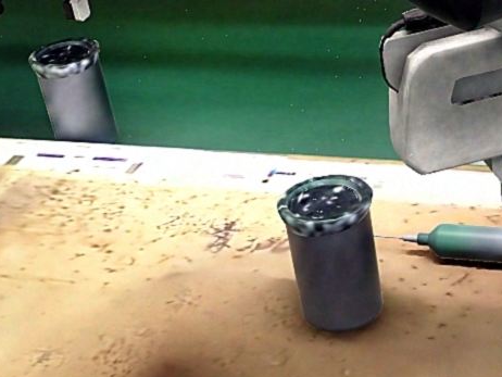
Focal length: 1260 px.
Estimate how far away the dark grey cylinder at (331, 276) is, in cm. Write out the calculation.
Physical span ≈ 11.1 cm
Endpoints: (322, 176), (337, 332)
Span in pixels = sqrt((337 - 322)^2 + (332 - 176)^2) = 157 px
Distance = focal length * physical span / span in pixels = 1260 * 11.1 / 157 = 89.1 cm
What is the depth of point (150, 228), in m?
1.05
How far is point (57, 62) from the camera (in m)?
1.17
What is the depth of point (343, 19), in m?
1.42
